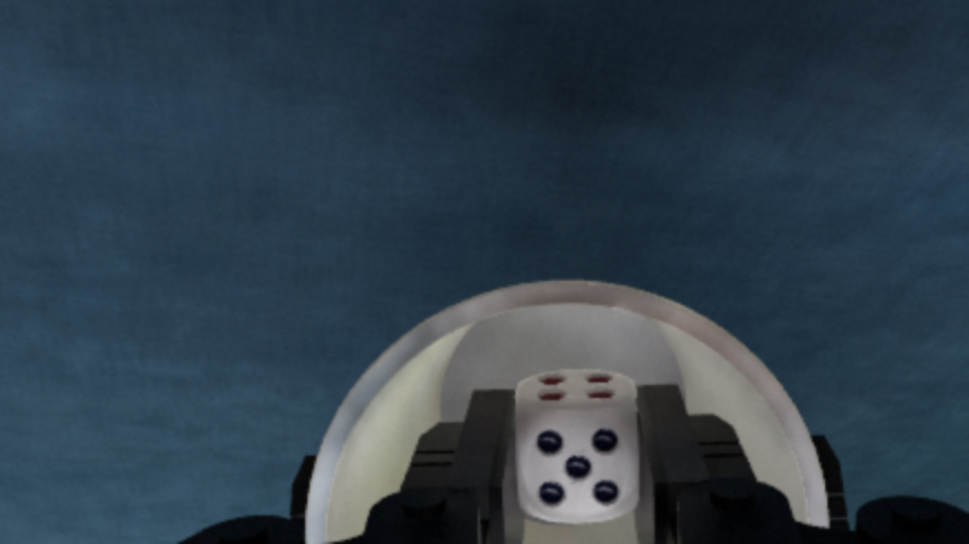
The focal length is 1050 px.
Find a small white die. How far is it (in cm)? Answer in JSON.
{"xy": [574, 421], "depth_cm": 14.3}
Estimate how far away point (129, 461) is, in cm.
36.3
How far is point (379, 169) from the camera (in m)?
0.233
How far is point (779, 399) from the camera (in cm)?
14.7
